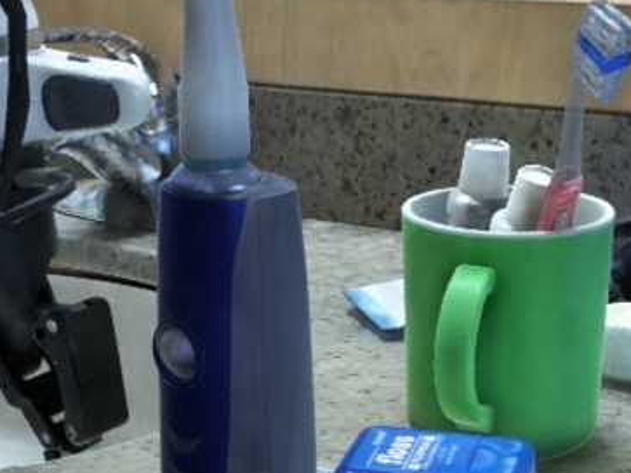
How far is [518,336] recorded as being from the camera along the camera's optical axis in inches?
19.13

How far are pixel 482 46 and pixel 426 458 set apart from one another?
0.43 metres

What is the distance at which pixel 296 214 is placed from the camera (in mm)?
255

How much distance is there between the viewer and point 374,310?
2.170 feet

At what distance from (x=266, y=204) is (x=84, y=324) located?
0.38 m

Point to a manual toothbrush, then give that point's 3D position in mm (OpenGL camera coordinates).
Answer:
(607, 59), at (85, 52, -418)

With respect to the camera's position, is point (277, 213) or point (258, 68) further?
point (258, 68)

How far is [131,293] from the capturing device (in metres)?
0.83

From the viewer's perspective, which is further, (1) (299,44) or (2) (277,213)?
(1) (299,44)

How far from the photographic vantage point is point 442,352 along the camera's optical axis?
0.46 meters

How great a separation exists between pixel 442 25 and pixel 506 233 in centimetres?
33.7

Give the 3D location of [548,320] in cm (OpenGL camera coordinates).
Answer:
(8.0, -2.9, -48.6)

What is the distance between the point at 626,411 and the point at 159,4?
1.481ft

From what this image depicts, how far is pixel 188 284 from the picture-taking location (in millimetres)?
250

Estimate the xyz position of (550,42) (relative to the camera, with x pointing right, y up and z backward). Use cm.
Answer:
(12.5, 10.3, -76.3)

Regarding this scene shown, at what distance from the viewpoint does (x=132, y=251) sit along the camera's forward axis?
804 millimetres

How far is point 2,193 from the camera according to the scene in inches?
20.19
